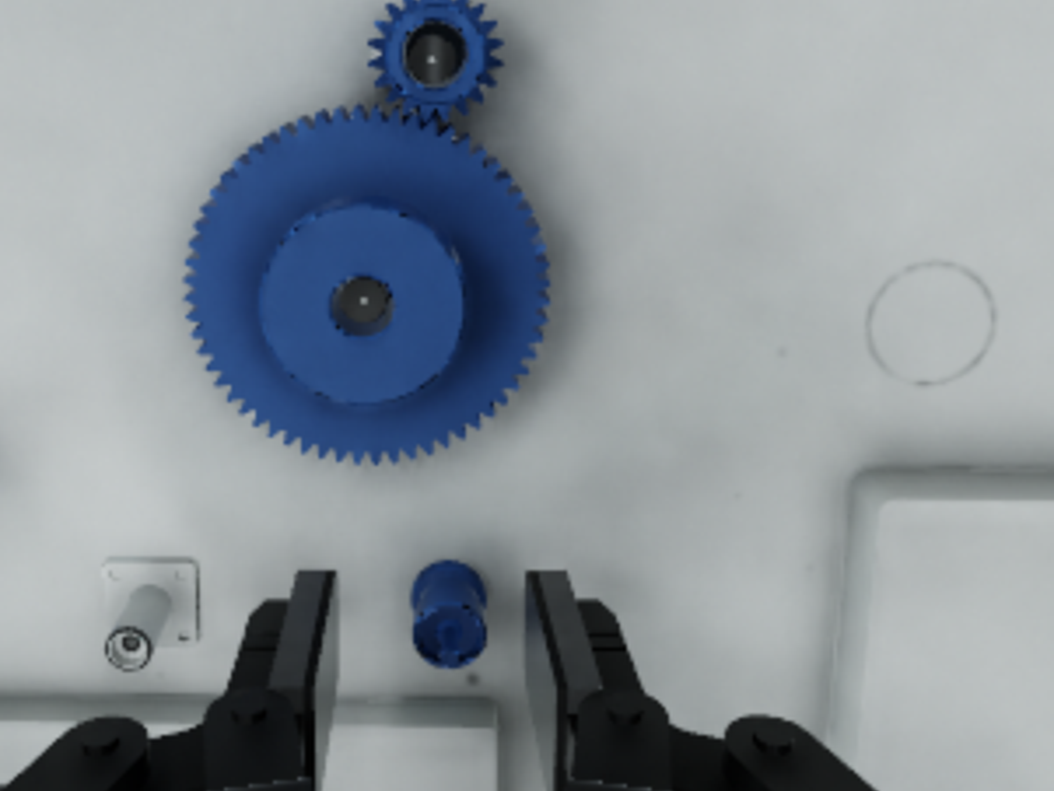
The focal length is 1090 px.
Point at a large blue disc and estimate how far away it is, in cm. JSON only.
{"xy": [481, 232], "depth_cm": 18.3}
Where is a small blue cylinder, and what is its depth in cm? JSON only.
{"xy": [453, 621], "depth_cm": 19.3}
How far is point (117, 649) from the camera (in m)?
0.193
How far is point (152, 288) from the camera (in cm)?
19.6
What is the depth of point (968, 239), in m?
0.192
